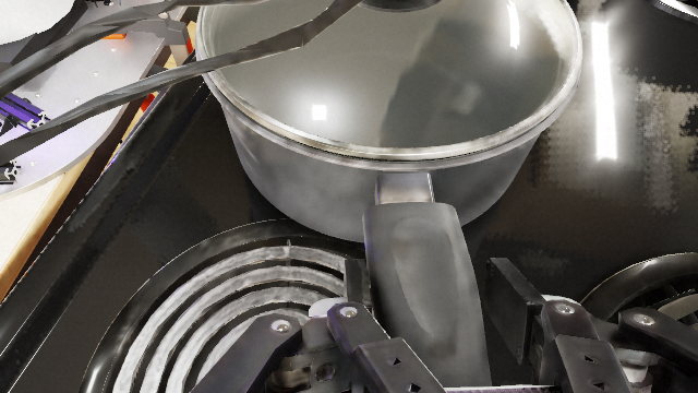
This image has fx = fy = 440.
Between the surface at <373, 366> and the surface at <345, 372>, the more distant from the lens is the surface at <345, 372>.
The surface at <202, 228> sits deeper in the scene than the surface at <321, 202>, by 1.7 inches.
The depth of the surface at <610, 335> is 4.7 inches.
